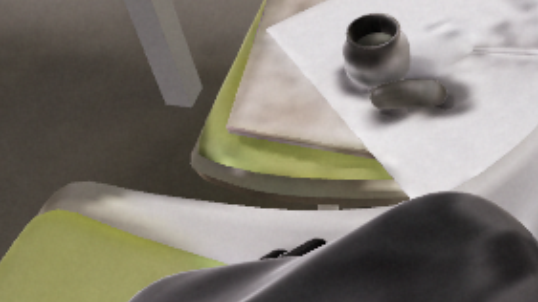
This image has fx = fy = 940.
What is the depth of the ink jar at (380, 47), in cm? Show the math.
Real size ≈ 6.1 cm
Endpoints: (342, 59), (407, 39)
Apparent size = √((407 − 342)² + (59 − 39)²) = 68 px
Depth = focal length × real size / apparent size = 940 × 6.1 / 68 = 84.3 cm
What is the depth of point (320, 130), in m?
0.84
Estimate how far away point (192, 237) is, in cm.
81.9
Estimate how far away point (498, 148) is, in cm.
77.3
